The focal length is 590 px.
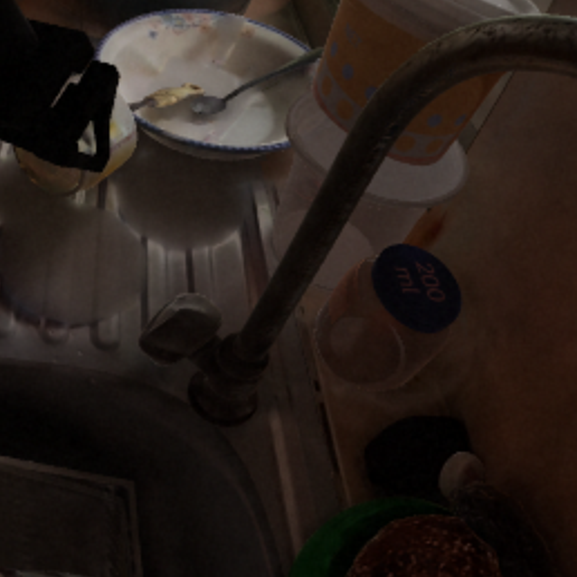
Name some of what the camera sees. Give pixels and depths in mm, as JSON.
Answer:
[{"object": "swan neck tap spout", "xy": [390, 112], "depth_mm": 195}, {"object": "round reddish-brown dome", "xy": [439, 573], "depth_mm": 263}]

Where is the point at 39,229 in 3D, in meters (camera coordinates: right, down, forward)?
(-0.179, -0.037, 0.399)

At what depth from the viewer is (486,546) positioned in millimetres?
283

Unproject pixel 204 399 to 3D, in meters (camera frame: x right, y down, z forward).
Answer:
(-0.050, 0.069, 0.358)

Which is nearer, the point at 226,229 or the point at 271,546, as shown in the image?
the point at 271,546

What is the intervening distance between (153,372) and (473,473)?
0.21 m

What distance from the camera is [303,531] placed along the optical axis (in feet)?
1.07

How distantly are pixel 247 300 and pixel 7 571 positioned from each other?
24.6 centimetres

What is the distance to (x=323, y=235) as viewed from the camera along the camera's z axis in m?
0.24

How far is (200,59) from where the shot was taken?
0.55 metres

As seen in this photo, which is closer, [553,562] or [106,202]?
[553,562]

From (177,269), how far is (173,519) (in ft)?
0.62

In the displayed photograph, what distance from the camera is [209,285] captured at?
1.389 ft

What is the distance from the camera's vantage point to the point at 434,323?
1.132ft

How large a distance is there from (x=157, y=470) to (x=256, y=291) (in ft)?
0.50

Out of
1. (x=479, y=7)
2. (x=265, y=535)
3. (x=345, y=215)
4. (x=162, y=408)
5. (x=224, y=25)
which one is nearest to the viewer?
(x=345, y=215)

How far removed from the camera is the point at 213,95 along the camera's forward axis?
21.11 inches

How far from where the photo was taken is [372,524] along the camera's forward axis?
12.72 inches
